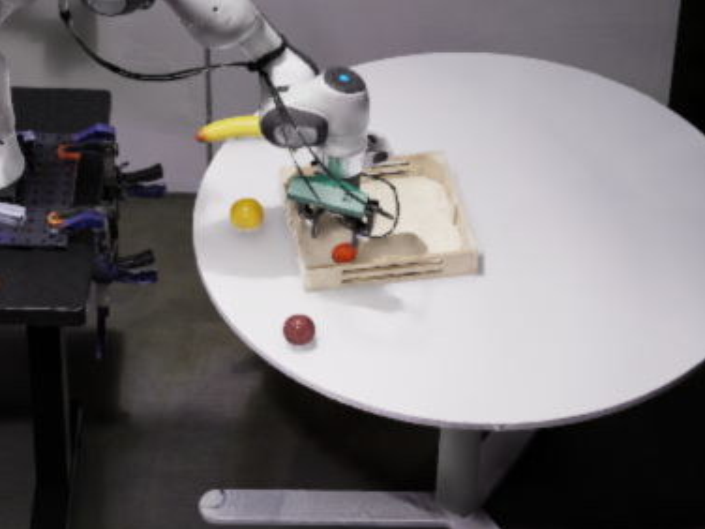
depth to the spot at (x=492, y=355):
4.37 metres
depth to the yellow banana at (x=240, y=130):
4.77 metres
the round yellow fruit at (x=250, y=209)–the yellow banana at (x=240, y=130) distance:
0.26 metres
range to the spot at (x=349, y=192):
4.19 metres
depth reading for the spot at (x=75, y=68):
5.58 metres
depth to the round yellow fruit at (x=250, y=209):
4.56 metres
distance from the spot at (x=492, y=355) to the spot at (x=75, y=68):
1.57 metres
